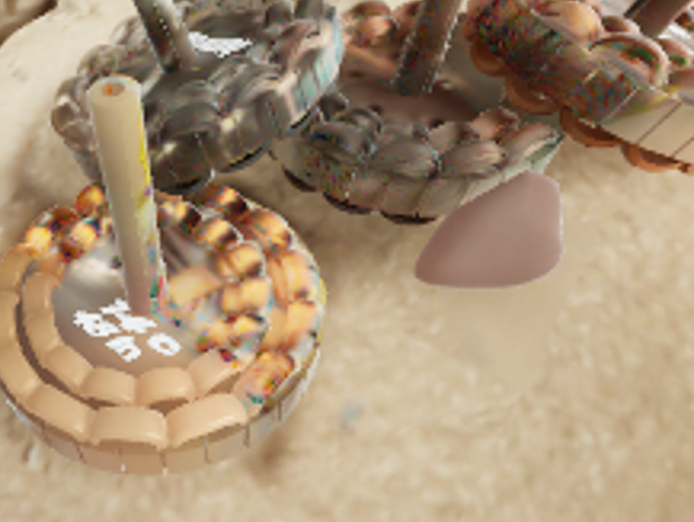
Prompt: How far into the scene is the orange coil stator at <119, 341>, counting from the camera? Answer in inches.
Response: approx. 11.0 inches

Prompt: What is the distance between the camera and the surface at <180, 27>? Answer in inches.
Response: approx. 13.6 inches

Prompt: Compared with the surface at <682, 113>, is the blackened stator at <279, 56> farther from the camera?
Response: no

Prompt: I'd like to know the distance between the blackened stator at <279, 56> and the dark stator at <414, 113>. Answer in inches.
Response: approx. 3.7 inches

